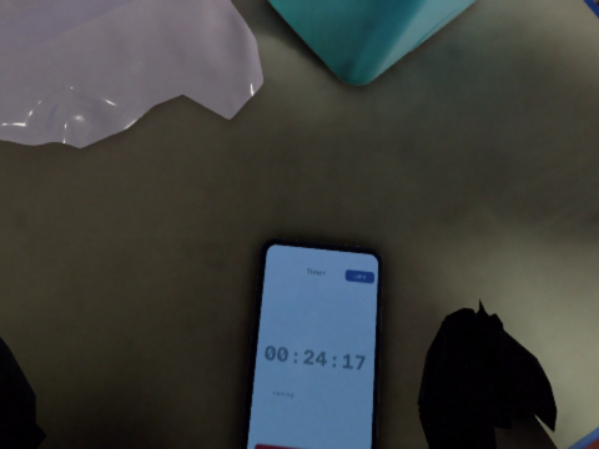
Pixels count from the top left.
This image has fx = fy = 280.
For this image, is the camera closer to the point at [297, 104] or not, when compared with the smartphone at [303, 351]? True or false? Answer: False.
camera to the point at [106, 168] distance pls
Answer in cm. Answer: 18 cm.
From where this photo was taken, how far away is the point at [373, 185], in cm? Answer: 20 cm.
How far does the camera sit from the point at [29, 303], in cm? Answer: 16 cm.
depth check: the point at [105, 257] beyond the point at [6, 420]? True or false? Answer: True.
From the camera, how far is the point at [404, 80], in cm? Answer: 22 cm.
